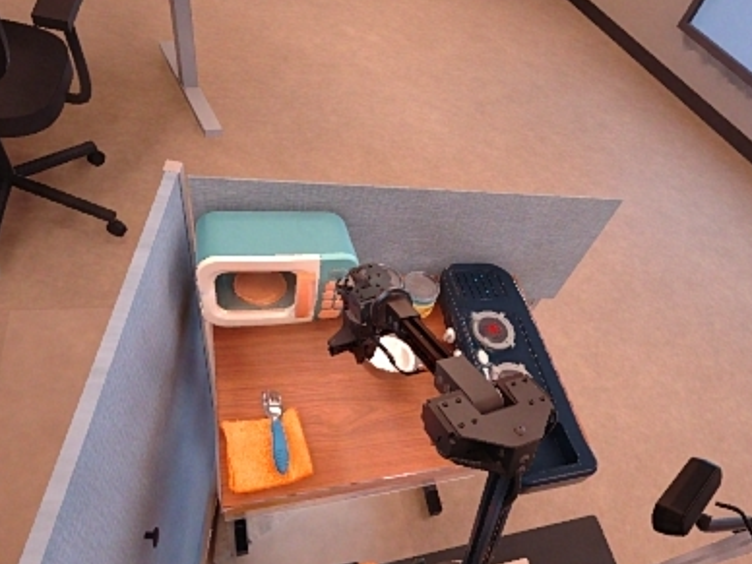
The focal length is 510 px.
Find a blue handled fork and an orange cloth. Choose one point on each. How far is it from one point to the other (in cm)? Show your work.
Blue handled fork: at (274, 411), depth ≈ 75.3 cm
Orange cloth: at (241, 458), depth ≈ 70.2 cm
Offset across the image ≈ 6.5 cm
Depth offset = 75.3 − 70.2 = 5.1 cm
Total distance = √(offset across the image² + depth offset²) = √(6.5² + 5.1²) = 8.3 cm
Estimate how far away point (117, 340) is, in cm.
55.0
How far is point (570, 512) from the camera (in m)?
1.619
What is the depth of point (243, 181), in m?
0.733
